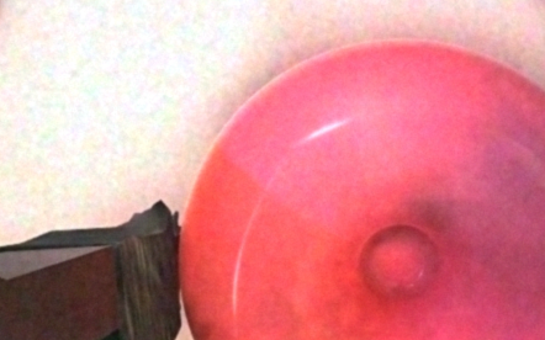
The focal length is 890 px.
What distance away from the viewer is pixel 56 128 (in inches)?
5.50

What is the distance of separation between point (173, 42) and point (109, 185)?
0.081 ft

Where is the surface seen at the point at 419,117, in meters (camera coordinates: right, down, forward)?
(0.017, -0.006, 0.103)

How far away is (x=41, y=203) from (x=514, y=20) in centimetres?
7.9

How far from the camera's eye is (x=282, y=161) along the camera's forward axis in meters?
0.10

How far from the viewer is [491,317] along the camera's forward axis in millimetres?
109

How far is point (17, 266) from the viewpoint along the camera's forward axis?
0.266 feet

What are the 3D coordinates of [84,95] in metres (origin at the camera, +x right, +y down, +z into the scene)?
(-0.029, -0.011, 0.139)

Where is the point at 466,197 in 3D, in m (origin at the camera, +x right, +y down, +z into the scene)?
(0.023, 0.003, 0.105)

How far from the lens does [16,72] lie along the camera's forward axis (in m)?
0.14

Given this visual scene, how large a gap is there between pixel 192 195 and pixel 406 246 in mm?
30

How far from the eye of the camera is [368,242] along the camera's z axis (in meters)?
0.12

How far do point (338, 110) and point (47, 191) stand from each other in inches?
2.30

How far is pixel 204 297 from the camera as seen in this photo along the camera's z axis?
0.361 ft

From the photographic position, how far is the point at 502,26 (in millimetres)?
133

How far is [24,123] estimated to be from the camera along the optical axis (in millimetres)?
140
